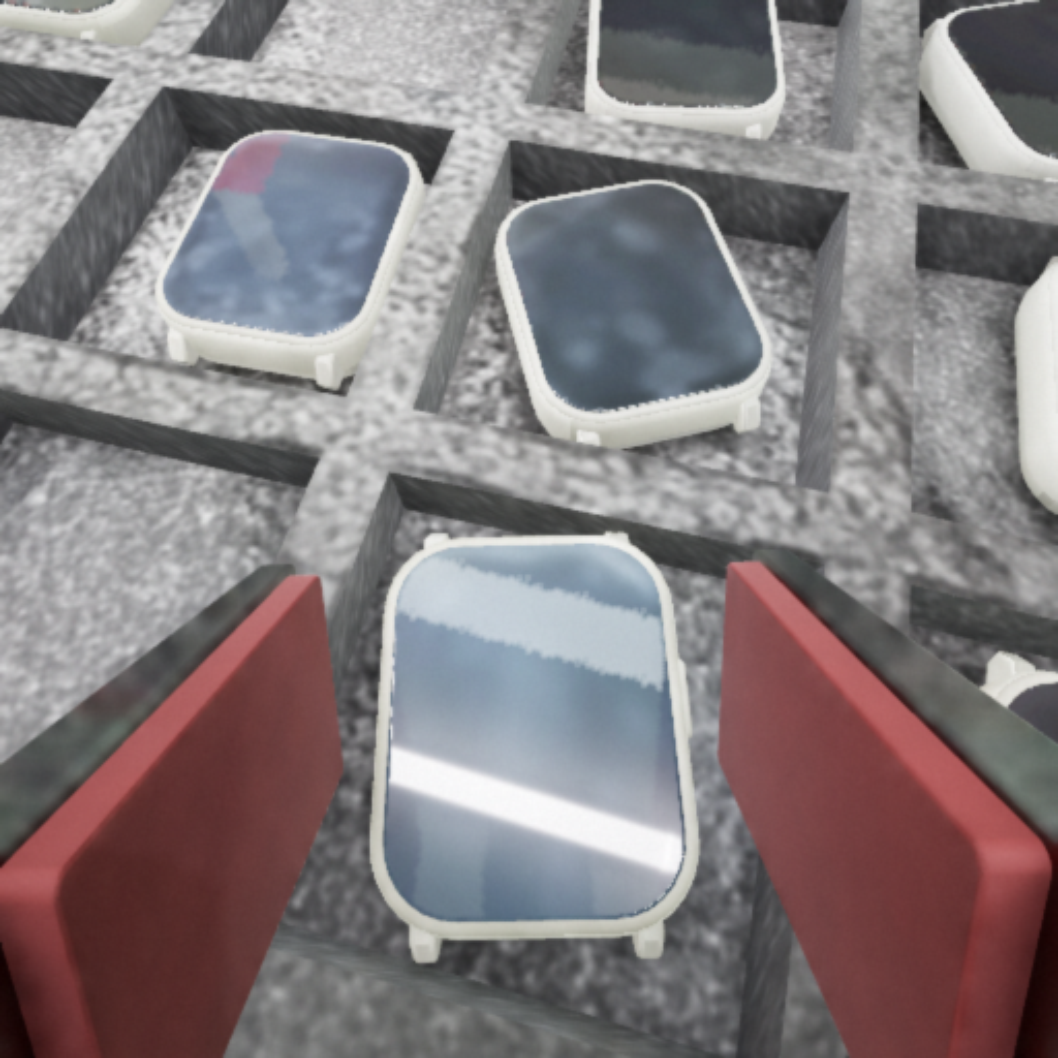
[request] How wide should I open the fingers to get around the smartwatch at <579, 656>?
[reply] 3.7cm
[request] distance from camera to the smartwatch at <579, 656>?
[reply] 8.6cm
